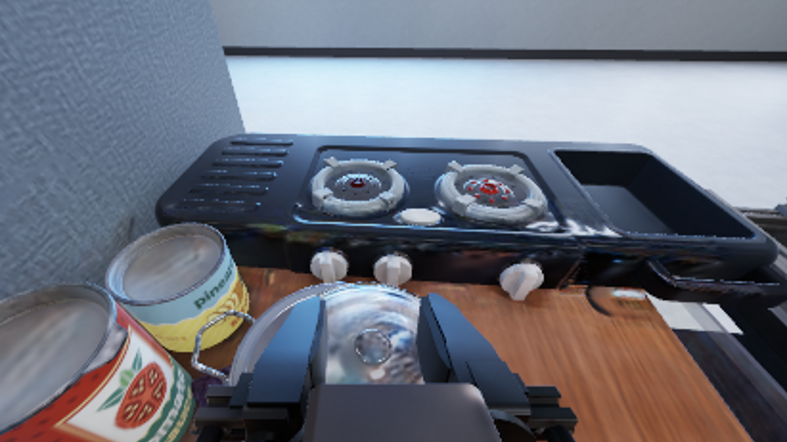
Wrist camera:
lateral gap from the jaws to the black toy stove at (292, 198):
59 mm left.
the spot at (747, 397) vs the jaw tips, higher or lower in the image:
Lower.
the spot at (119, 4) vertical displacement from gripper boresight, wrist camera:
142 mm up.
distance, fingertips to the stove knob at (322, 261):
97 mm.
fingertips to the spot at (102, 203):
201 mm left; 7 mm up; 123 mm forward.
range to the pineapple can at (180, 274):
177 mm.
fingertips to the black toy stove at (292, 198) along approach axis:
145 mm.
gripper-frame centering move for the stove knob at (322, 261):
30 mm left; 24 mm down.
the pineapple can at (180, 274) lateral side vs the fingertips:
Left.
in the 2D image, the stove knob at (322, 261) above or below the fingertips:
Above.
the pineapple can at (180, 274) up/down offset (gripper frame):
16 mm down.
